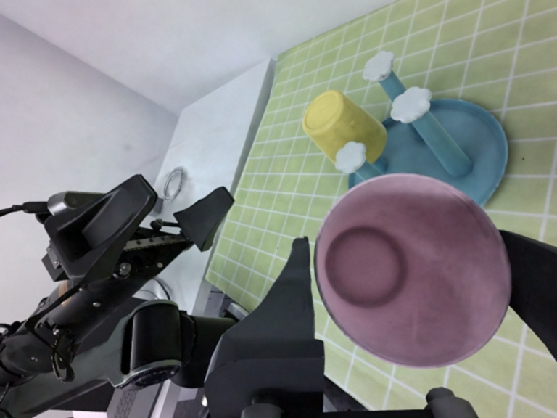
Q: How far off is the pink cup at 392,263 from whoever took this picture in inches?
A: 7.2
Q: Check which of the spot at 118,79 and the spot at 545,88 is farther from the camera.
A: spot at 118,79
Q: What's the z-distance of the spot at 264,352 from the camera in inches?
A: 1.9
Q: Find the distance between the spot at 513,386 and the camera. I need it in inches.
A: 8.9
